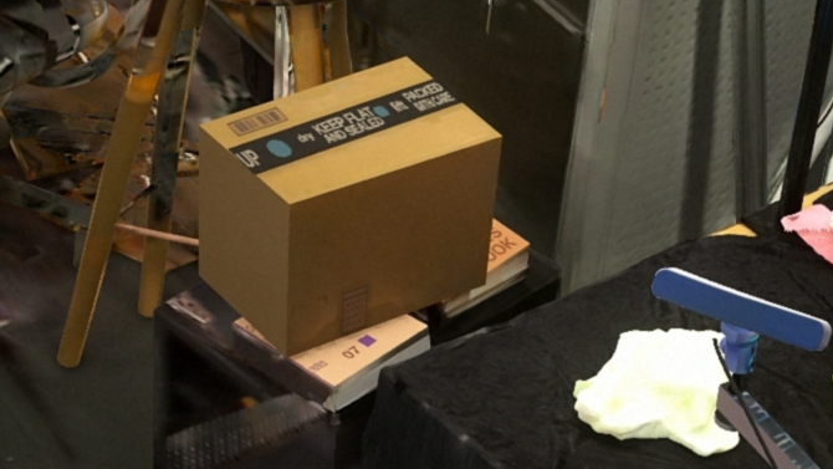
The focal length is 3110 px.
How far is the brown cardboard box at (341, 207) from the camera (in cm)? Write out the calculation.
True size ≈ 42.8 cm
Endpoints: (199, 256), (499, 155)
Apparent size = √((499 − 199)² + (256 − 155)²) = 317 px
Depth = focal length × true size / apparent size = 3110 × 42.8 / 317 = 419.9 cm
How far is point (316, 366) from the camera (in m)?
4.127
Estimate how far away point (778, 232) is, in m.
3.939
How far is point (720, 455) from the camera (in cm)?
358.4
